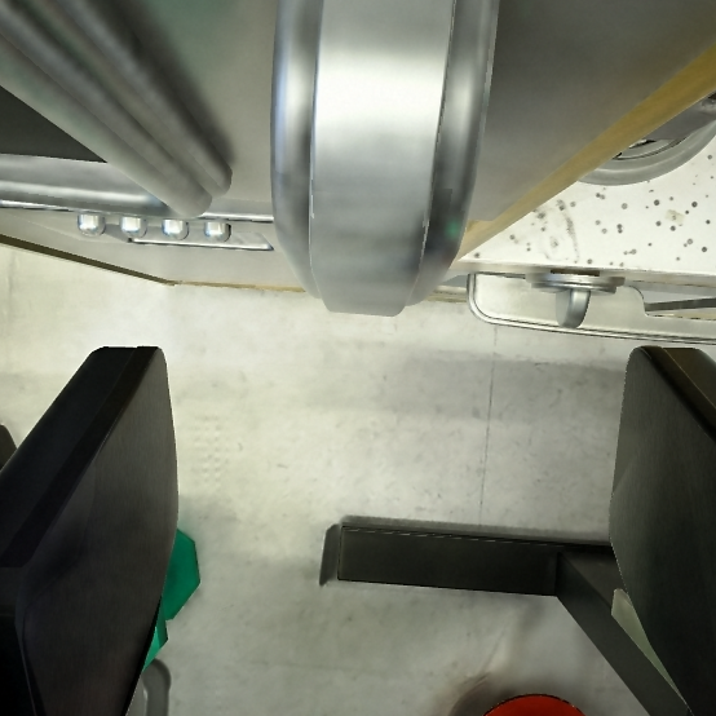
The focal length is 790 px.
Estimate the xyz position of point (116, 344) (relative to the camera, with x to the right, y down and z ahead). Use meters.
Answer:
(-0.301, -0.017, 0.987)

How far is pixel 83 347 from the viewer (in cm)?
98.7

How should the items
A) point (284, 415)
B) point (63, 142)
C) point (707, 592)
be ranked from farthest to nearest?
point (284, 415) > point (63, 142) > point (707, 592)

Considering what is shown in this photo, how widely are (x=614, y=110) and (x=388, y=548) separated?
34.95 inches

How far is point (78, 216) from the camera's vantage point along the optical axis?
0.338 m

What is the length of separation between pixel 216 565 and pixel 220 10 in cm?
96.8

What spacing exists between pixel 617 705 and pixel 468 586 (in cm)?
26.0

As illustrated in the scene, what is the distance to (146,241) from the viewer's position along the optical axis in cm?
44.6

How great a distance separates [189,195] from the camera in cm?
16.8

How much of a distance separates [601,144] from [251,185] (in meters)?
0.093

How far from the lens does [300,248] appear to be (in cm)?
7.9

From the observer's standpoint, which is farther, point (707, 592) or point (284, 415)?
point (284, 415)

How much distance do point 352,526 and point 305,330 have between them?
249mm

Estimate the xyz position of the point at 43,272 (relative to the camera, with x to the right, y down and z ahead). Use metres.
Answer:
(-0.391, -0.107, 0.983)

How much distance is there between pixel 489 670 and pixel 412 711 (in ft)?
0.364

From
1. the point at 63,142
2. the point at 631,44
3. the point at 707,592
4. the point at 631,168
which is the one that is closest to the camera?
the point at 707,592

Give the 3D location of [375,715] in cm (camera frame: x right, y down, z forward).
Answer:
(2.2, 45.7, 100.9)

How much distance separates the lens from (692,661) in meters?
0.061

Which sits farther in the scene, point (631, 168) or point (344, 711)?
point (344, 711)

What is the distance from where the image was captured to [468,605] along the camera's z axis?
100.6 cm

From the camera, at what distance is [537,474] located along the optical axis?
1.001 metres

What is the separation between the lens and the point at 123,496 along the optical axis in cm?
6.1

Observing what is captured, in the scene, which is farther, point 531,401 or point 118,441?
point 531,401
